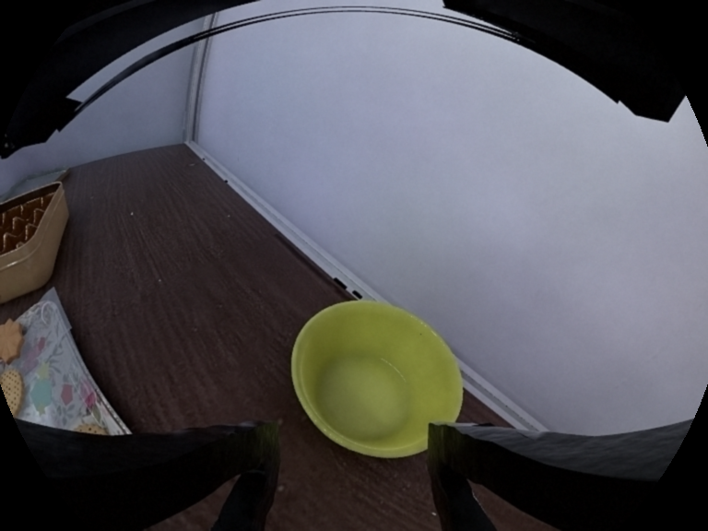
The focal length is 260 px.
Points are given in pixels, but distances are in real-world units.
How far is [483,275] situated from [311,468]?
8.37 inches

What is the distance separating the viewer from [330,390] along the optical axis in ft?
0.575

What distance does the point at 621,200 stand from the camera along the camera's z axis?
0.115 m

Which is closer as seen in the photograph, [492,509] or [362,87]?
[492,509]

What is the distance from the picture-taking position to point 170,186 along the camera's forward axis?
348mm

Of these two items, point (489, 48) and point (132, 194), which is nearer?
point (489, 48)

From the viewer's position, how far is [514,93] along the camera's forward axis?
0.481 ft

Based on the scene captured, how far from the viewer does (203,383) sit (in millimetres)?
151

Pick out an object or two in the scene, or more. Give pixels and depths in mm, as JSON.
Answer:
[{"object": "beige cookie box", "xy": [67, 215], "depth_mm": 205}, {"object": "clear plastic packet", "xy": [88, 383], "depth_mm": 95}, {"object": "yellow-green bowl", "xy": [386, 357], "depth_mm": 207}]

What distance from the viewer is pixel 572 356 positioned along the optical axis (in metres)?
0.171

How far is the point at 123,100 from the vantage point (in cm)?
37.1

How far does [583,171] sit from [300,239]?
0.330 meters

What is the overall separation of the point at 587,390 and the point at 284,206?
47.0 centimetres

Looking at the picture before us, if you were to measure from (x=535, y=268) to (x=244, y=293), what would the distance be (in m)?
0.266

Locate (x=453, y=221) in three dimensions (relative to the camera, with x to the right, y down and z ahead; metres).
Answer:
(0.092, -0.041, 0.224)

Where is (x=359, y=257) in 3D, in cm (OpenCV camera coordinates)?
(0.7, -1.0, 31.6)

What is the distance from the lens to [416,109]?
209mm

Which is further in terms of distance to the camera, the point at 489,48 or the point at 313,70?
the point at 313,70
